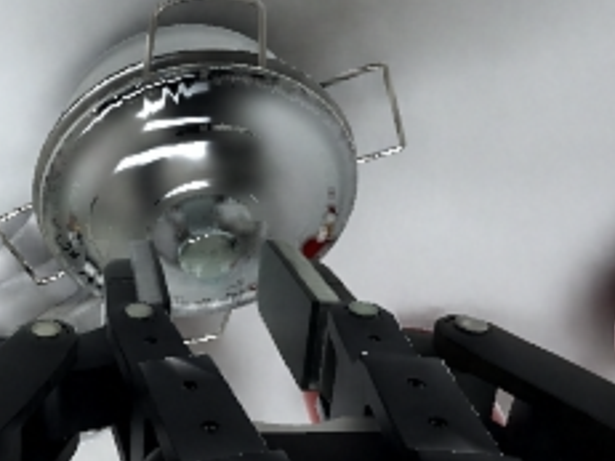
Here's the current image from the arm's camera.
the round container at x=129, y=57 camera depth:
18 centimeters
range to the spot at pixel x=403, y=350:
13 centimeters
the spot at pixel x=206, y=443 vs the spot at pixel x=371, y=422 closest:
The spot at pixel x=206, y=443
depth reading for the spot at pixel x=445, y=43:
23 centimeters
